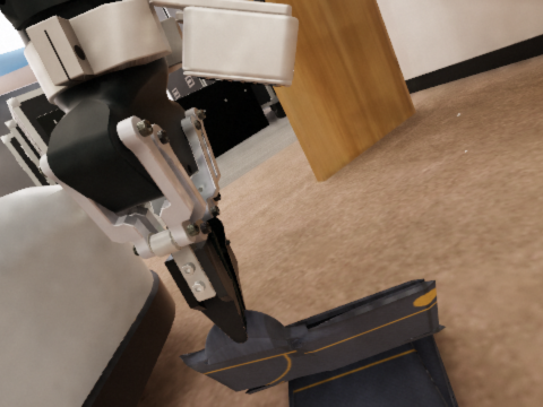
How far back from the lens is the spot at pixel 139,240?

5.5 inches from the camera.

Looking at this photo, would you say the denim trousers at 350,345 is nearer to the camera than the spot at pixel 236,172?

yes

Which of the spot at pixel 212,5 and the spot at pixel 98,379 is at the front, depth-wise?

It looks like the spot at pixel 212,5 is nearer.

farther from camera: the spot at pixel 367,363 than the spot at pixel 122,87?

yes

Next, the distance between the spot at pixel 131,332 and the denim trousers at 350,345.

Approximately 8.9 inches.

